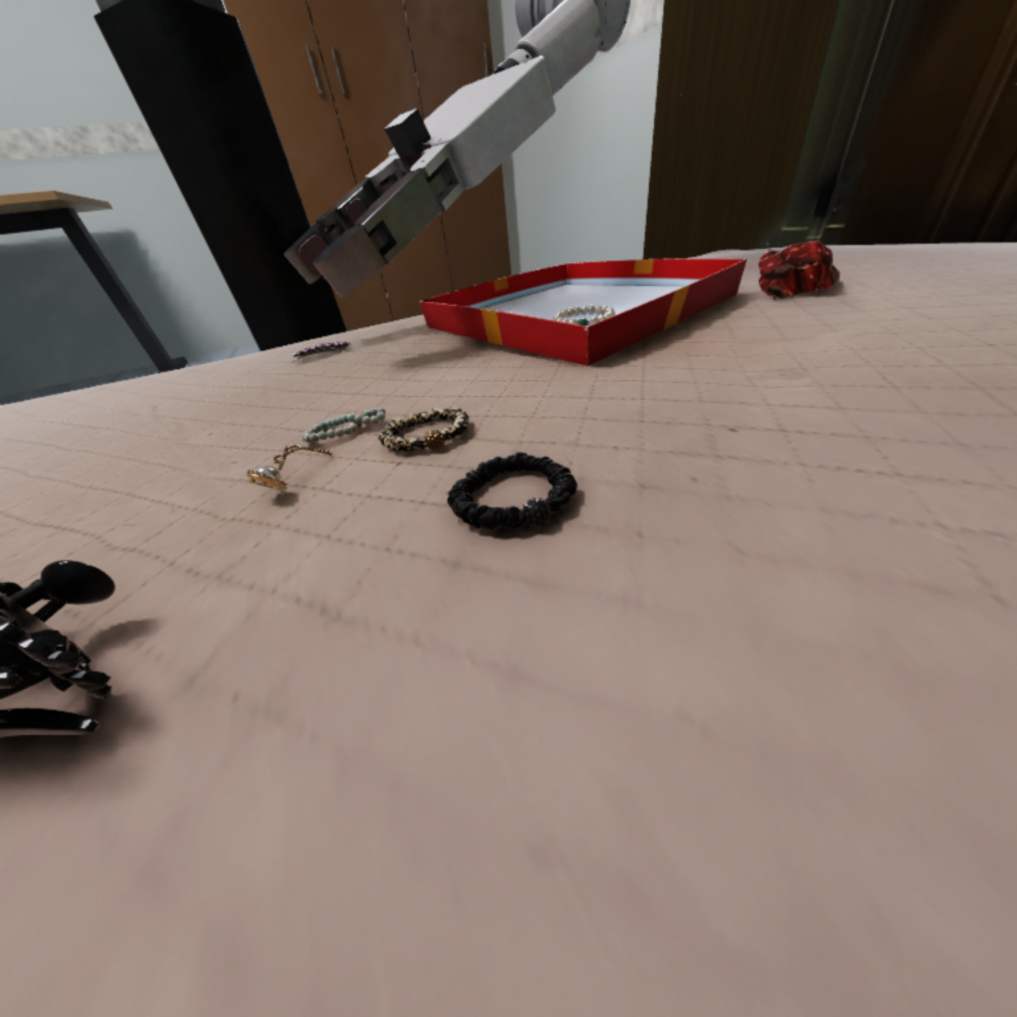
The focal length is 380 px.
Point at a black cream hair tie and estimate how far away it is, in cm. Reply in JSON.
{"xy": [453, 413], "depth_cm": 25.5}
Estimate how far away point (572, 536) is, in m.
0.154
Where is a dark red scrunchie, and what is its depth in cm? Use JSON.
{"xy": [809, 258], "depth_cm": 37.4}
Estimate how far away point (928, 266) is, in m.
0.417
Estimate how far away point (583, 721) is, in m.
0.099
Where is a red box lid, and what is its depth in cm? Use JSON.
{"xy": [505, 303], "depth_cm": 52.4}
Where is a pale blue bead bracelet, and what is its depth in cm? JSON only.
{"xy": [322, 435], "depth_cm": 25.9}
